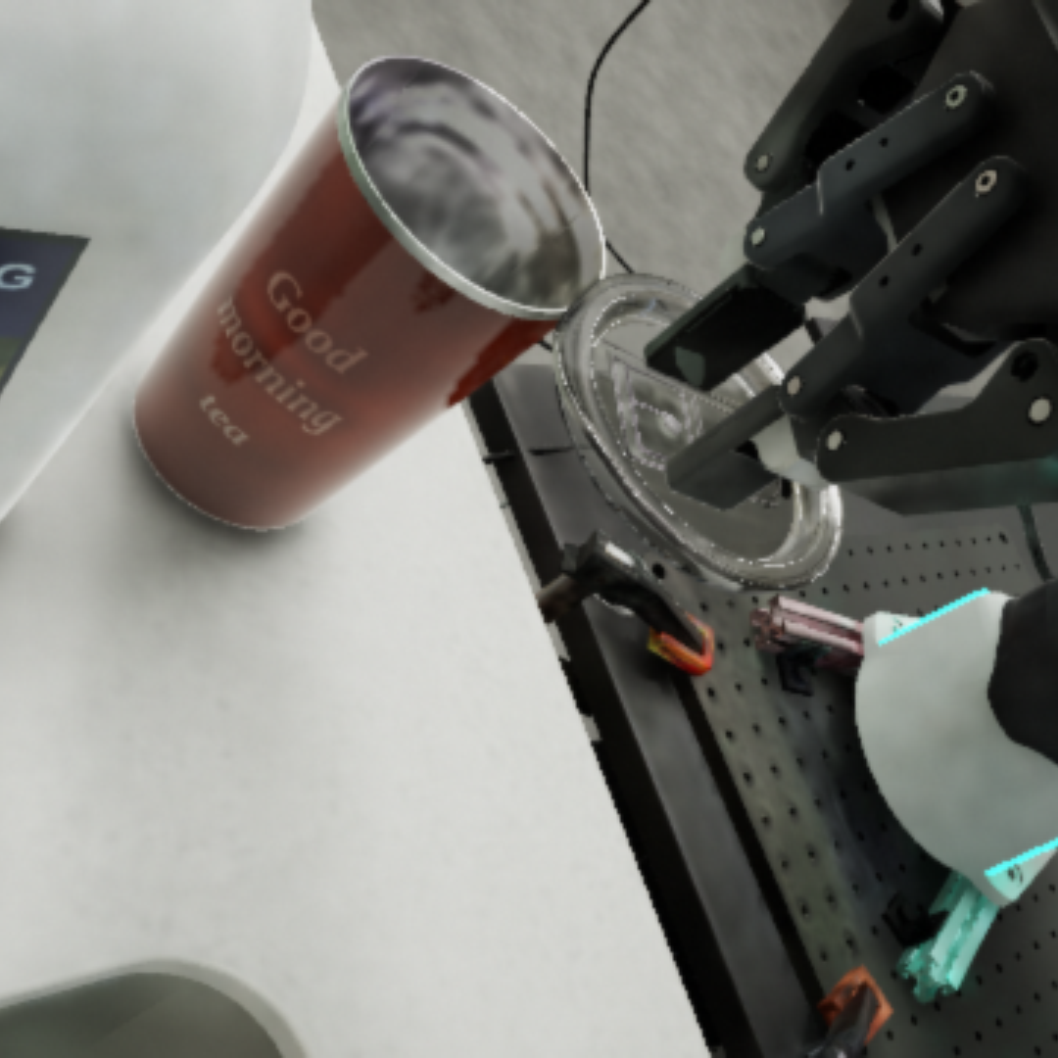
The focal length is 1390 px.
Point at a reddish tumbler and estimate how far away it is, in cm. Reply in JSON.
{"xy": [471, 207], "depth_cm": 43.7}
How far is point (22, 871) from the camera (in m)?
0.356
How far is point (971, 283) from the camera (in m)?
0.268
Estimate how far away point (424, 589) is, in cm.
50.0
